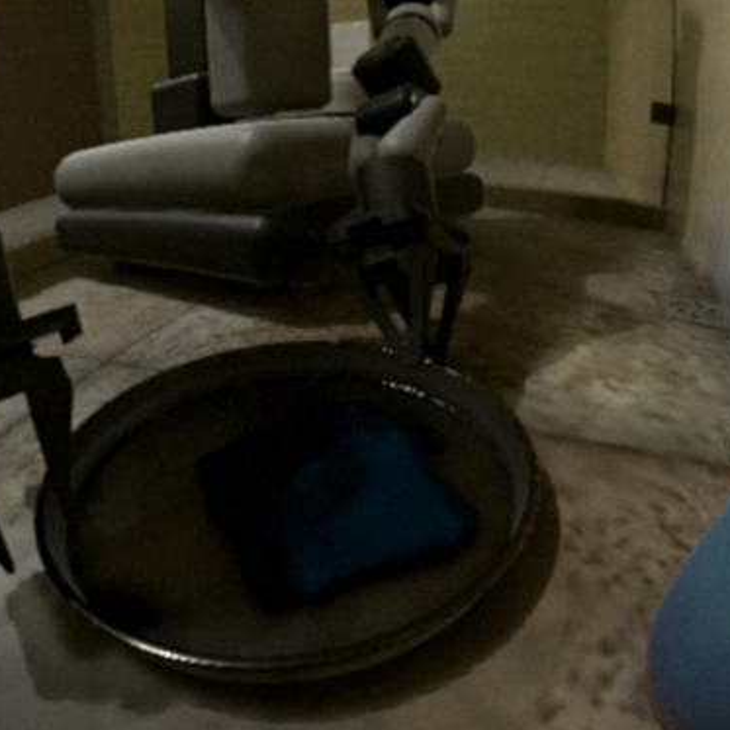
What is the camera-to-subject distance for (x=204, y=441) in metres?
0.322

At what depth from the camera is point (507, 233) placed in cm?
85.6

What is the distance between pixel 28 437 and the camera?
1.094 ft

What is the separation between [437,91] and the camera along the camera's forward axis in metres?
0.413

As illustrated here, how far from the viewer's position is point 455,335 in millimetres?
467

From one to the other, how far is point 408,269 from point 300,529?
17.6 centimetres

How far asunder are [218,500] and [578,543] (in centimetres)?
18.5

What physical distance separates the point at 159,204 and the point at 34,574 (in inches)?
17.45

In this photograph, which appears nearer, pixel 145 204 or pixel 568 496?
pixel 568 496

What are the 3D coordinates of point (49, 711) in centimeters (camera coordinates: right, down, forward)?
(-12.6, 13.5, 15.2)

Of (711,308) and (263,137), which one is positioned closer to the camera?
(263,137)

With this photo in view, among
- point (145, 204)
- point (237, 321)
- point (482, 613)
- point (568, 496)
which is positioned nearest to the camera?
point (482, 613)

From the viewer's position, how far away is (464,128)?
0.730m

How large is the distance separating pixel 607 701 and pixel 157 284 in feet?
2.148

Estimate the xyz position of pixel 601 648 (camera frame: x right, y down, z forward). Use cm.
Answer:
(9.9, 11.4, 18.1)

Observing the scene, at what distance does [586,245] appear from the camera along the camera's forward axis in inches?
31.61

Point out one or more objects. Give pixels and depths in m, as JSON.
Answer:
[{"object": "blue cloth", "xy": [318, 492], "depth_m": 0.264}]

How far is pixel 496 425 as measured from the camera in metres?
0.309
